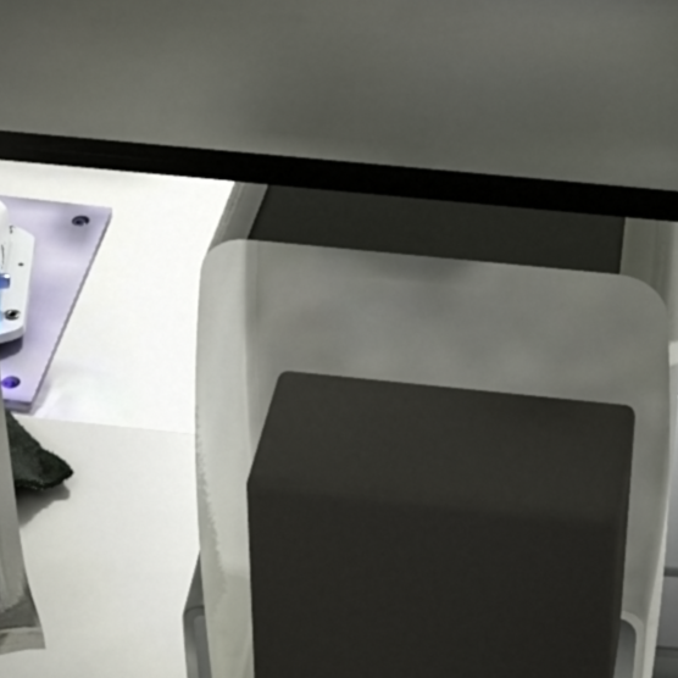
Prompt: What's the camera depth reading for the point at (34, 554) in m?
Response: The distance from the camera to the point at (34, 554) is 2.2 meters.

Prompt: How far is the dark grey box near (376, 560) from me, looking through this camera in m?
Response: The dark grey box near (376, 560) is at a depth of 1.5 meters.

Prompt: How far from the camera would you say the point at (66, 427) is in m?
Response: The point at (66, 427) is at a depth of 2.3 meters.

Prompt: From where this photo was taken, how far away is the point at (222, 74) in m?
Response: Looking through the camera, the point at (222, 74) is about 1.4 meters away.

Prompt: Depth check: is the point at (70, 210) in front of the point at (273, 296) from the camera's point of view?
Response: Nope

Prompt: Give the depth of the point at (148, 411) relative to the camera. Answer in m.
Response: The point at (148, 411) is at a depth of 2.6 meters.

Prompt: Tell me the distance from the viewpoint to the point at (98, 148). Answer in m.
Response: The range from the camera to the point at (98, 148) is 1.4 meters.

Prompt: Based on this photo, what's the distance between the point at (273, 296) and the point at (66, 427) in m?
Response: The distance of the point at (273, 296) from the point at (66, 427) is about 0.7 meters.

